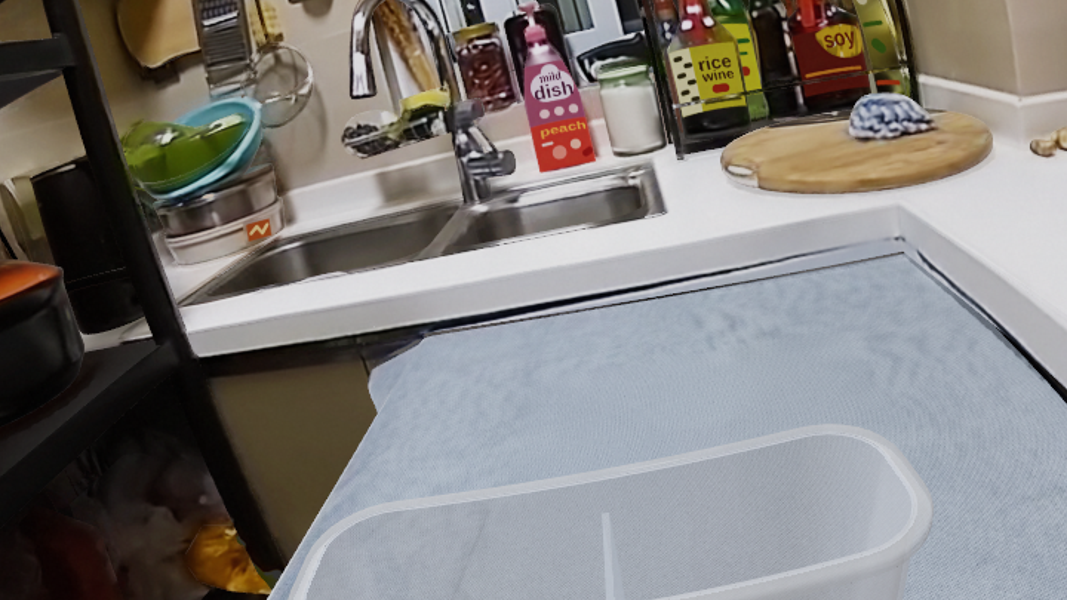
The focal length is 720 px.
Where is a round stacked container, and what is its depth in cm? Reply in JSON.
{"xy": [217, 220], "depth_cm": 123.5}
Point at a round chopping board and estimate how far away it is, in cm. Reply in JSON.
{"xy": [780, 157], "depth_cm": 78.5}
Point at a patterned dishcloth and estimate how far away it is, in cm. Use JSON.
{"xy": [883, 108], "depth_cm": 75.5}
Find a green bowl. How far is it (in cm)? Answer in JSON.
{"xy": [227, 150], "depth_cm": 117.8}
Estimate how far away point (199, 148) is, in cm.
117.9
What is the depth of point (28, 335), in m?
0.665
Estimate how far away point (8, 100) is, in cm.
77.0
